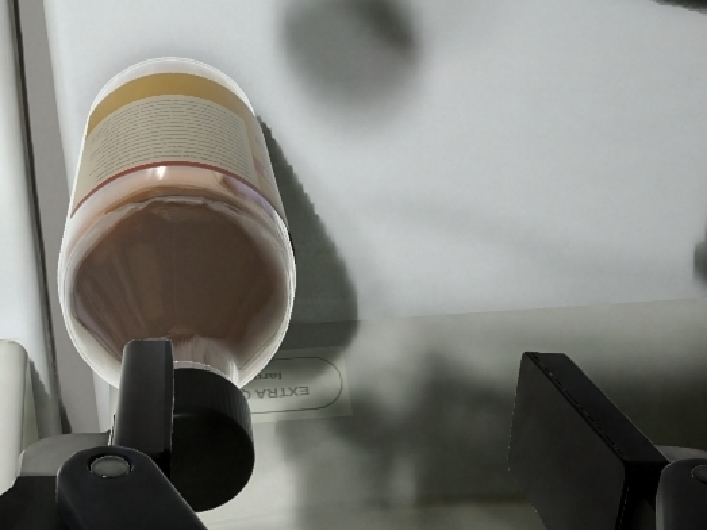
left or right from the gripper to the bottle at (134, 245): left
the bottle at (134, 245) forward distance from tips along the gripper's pointing direction: 3.6 inches
up-down alignment to the spot at (614, 85), tool frame: 0.4 inches up
the spot at (614, 85) sideways distance from gripper: 5.5 inches to the right
gripper advance needed to reach the spot at (614, 85): 8.9 inches
tool tip to the spot at (281, 381): 9.7 inches
